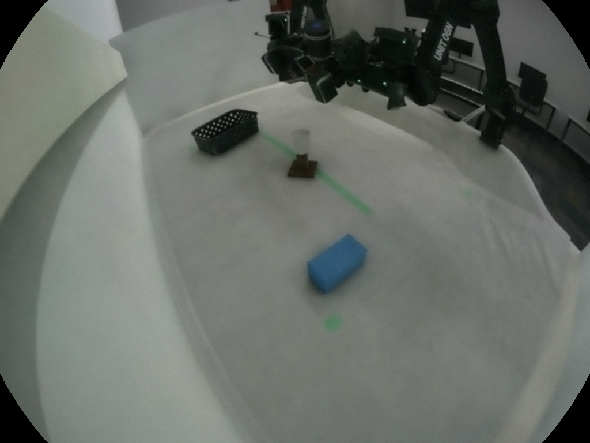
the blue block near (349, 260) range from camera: 0.31 metres
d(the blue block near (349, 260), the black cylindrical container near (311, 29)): 0.41 metres
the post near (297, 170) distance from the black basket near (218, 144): 0.25 metres
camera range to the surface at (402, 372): 0.23 metres
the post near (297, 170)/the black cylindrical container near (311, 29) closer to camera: the black cylindrical container
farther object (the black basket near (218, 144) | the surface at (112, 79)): the black basket near (218, 144)
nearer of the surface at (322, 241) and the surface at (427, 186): the surface at (322, 241)
